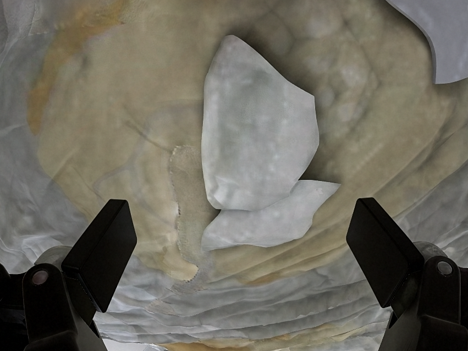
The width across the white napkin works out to 0.084 meters.
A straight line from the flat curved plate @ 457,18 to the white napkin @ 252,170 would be 0.220 meters long.
